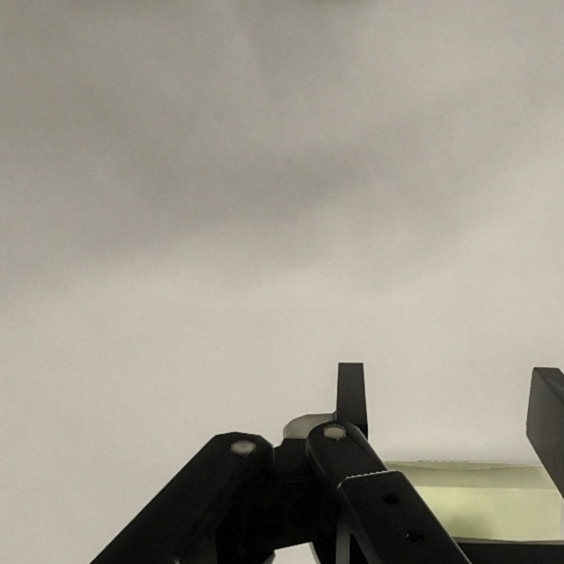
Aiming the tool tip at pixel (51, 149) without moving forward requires fifteen centimetres left and six centimetres up.
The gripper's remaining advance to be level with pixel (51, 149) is nine centimetres.
